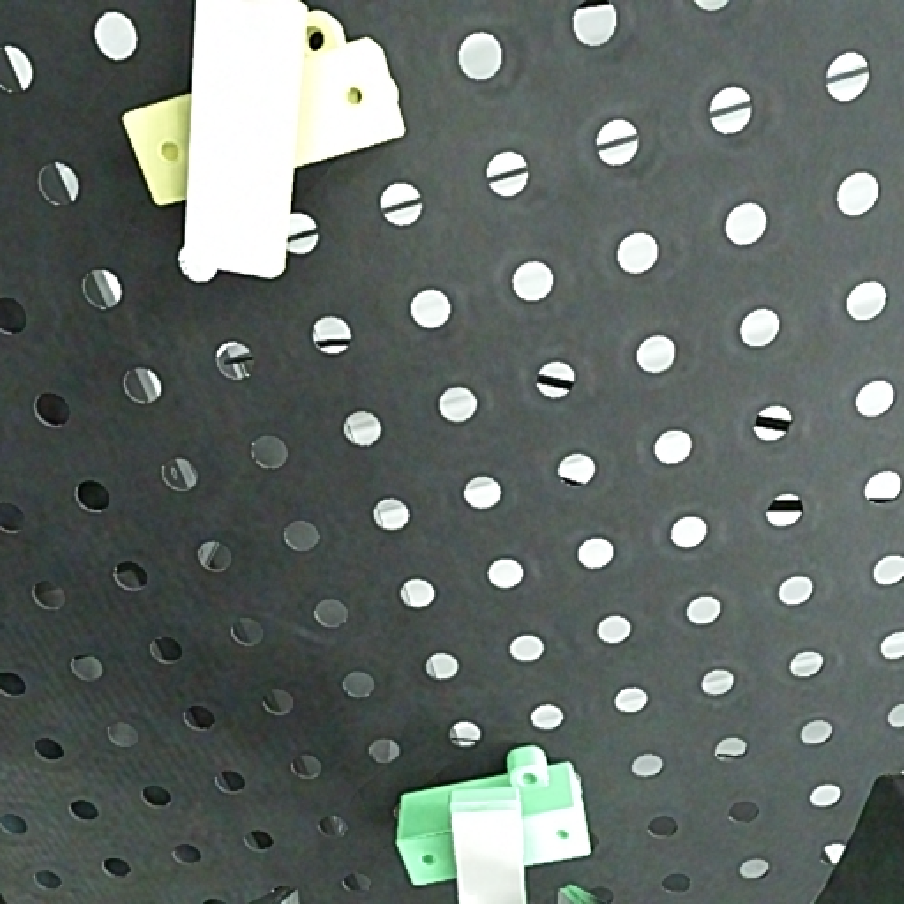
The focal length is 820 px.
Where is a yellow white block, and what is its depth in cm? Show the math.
Position in the image: (230, 225)
Opposite edges: (191, 134), (294, 139)
Span in the image = √((294 - 191)² + (139 - 134)²) = 103 px
Physical span ≈ 1.2 cm
Distance = focal length · physical span / span in the image = 820 · 1.2 / 103 = 9.6 cm
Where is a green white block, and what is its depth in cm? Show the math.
Position in the image: (491, 813)
Opposite edges: (454, 848), (522, 844)
Span in the image = √((522 - 454)² + (848 - 844)²) = 68 px
Physical span ≈ 1.2 cm
Distance = focal length · physical span / span in the image = 820 · 1.2 / 68 = 14.5 cm
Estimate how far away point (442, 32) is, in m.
0.112
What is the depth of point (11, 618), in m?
0.150
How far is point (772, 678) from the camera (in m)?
0.150
